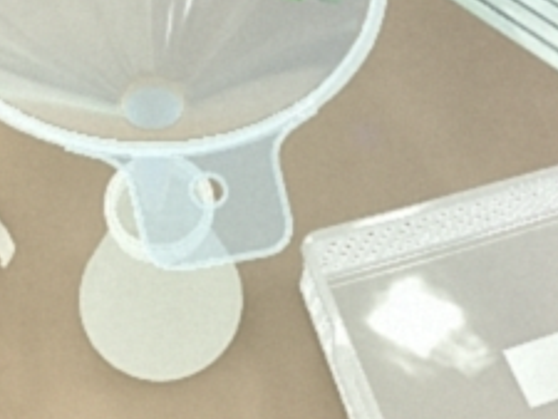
**Is point <432, 179> more remote from the camera than point <48, 229>? Reply YES or NO.**
YES

**Tell me the distance from the viewpoint to point <350, 162>.**
Point <350, 162> sits 46.5 centimeters from the camera.

**How far away from the viewer does point <50, 383> sit?**
The z-distance from the camera to point <50, 383> is 36.8 centimeters.

**Point <460, 115> closer than 28 centimeters to the lens? Reply YES or NO.**
NO

**Q: distance between point <48, 229> and point <50, 383>?**
Point <48, 229> and point <50, 383> are 10.2 centimeters apart.

